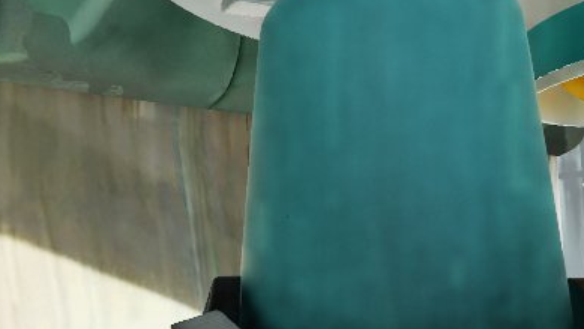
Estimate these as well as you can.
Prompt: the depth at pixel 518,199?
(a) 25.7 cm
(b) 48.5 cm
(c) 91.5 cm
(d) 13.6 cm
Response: d

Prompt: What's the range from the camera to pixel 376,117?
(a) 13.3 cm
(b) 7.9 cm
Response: a

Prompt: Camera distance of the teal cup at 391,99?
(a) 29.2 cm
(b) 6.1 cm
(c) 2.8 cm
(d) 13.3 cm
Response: d

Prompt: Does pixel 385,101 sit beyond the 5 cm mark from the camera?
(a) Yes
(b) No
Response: a

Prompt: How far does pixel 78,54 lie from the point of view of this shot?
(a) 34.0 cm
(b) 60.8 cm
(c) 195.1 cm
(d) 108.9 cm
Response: c

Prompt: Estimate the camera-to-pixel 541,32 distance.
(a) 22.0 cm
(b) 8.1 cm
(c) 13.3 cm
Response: a

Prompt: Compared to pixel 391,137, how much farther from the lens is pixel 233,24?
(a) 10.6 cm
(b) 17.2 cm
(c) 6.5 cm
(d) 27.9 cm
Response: d

